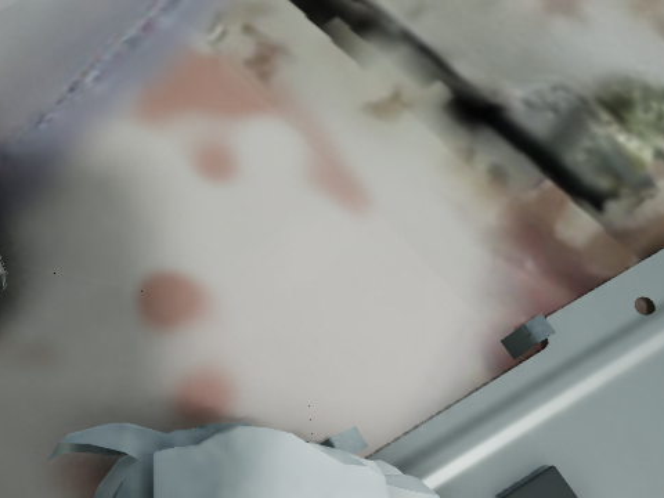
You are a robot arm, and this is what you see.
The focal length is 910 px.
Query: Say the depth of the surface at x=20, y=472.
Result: 11.4cm
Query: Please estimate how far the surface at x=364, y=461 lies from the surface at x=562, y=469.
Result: 4.0cm
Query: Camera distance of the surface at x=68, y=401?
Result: 11.8cm
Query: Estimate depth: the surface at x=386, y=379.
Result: 12.2cm
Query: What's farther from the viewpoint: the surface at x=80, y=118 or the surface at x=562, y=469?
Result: the surface at x=80, y=118
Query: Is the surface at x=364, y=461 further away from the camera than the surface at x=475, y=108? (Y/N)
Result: N
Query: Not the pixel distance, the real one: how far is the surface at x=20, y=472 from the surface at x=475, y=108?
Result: 8.5cm
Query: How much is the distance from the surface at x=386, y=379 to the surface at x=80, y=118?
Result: 6.2cm
